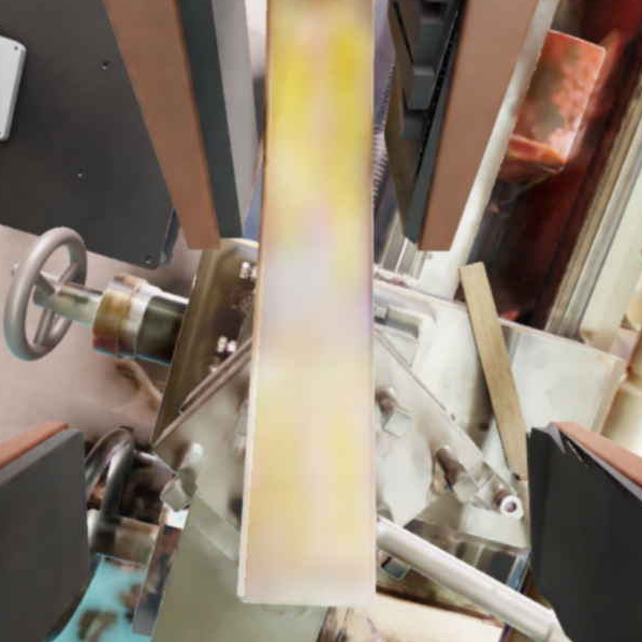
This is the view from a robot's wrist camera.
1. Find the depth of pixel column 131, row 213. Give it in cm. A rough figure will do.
about 97 cm
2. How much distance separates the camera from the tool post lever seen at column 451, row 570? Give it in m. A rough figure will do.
about 0.20 m
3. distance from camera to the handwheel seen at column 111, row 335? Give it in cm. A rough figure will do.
about 47 cm
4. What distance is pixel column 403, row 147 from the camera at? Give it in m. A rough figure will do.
about 0.07 m
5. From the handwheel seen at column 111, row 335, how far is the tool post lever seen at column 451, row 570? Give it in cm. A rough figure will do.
about 37 cm
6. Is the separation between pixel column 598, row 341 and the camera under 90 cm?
yep
